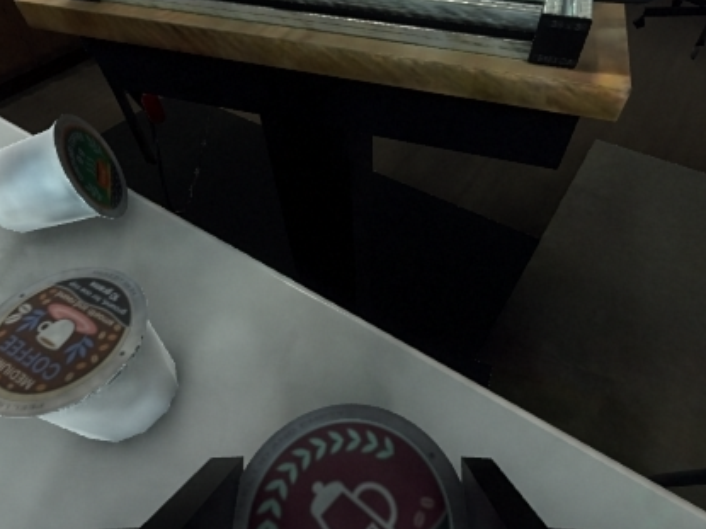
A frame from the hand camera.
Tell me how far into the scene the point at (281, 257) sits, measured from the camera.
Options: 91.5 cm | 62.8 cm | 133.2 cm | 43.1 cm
133.2 cm

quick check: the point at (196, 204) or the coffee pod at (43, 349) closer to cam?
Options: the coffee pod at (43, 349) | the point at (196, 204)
the coffee pod at (43, 349)

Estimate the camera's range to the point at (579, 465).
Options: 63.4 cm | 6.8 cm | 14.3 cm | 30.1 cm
14.3 cm

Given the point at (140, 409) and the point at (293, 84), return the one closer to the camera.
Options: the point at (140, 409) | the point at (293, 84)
the point at (140, 409)

